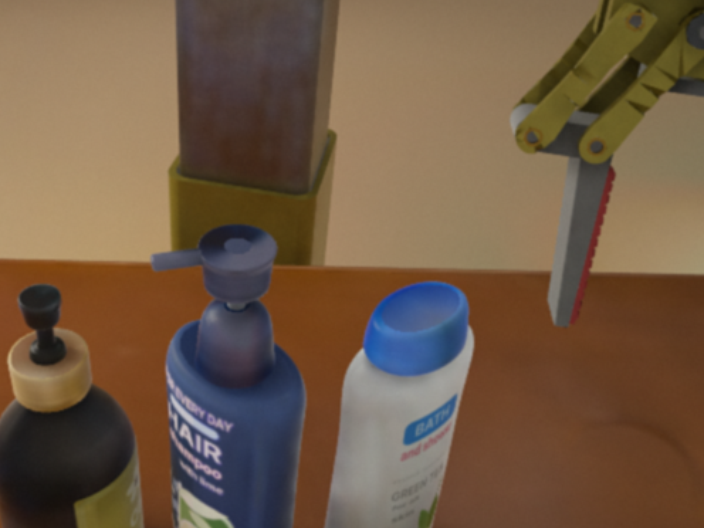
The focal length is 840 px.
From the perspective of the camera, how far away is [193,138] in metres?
0.753

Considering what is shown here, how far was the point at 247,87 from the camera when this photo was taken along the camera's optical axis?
2.348ft

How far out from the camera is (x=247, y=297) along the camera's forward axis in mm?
370

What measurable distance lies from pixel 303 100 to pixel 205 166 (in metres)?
0.118

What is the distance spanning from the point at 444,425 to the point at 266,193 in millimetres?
379

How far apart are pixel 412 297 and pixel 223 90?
37.8 cm

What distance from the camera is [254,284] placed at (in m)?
0.367

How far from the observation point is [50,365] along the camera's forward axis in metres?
0.397

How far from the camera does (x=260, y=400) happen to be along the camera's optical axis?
392mm

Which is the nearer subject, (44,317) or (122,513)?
(44,317)

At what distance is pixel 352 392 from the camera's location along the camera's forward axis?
40.1cm

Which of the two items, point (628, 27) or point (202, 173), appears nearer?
point (628, 27)

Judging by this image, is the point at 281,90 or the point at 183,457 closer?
the point at 183,457

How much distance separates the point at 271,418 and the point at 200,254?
3.37 inches

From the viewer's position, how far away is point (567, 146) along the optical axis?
0.892ft

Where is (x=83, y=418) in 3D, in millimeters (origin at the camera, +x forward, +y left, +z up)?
(417, 134, -77)

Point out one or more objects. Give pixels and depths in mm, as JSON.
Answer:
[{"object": "dark blue pump bottle", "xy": [250, 444], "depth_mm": 399}, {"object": "black pump bottle", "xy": [64, 486], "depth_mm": 413}, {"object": "white toiletry bottle", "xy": [400, 440], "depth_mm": 421}]

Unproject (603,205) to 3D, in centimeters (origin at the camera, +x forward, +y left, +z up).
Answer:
(27.9, -8.2, 1.9)
